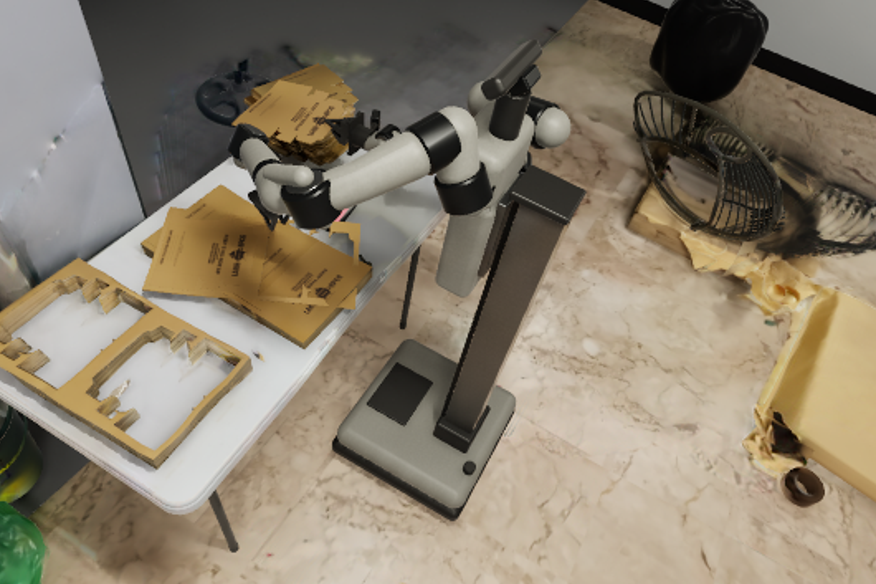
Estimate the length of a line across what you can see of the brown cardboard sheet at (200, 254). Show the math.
Physical size ≈ 22.0 cm
Edges: (161, 248), (252, 263)
Size in the image = √((252 − 161)² + (263 − 248)²) = 92 px
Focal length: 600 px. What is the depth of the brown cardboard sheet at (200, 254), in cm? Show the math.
Depth = focal length × physical size ÷ size in the image = 600 × 22.0 ÷ 92 = 143.5 cm
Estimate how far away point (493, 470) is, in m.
2.136
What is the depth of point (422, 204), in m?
1.788
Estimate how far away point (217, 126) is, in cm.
295.8
